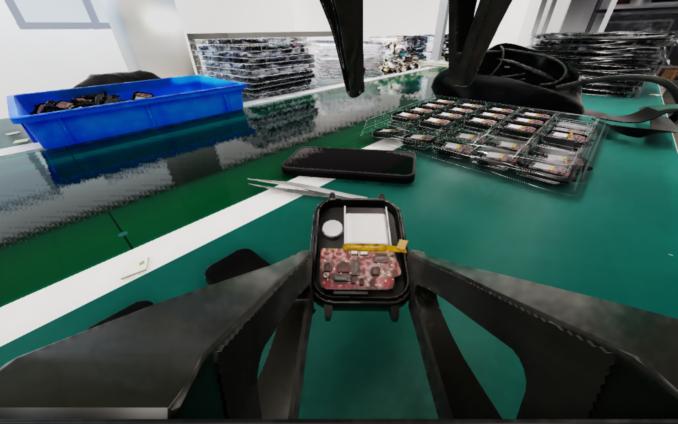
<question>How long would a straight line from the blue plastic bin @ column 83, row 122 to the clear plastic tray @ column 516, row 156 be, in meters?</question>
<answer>0.630 m</answer>
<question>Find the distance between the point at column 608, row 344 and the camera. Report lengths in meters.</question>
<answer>0.027 m</answer>
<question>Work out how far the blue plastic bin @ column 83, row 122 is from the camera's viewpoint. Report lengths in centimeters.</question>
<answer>43.2 cm</answer>
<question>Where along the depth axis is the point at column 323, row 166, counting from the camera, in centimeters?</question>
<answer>32.7 cm</answer>
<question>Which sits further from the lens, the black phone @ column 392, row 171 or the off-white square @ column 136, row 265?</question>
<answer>the black phone</answer>
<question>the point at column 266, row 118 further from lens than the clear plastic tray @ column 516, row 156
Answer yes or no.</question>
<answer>yes</answer>
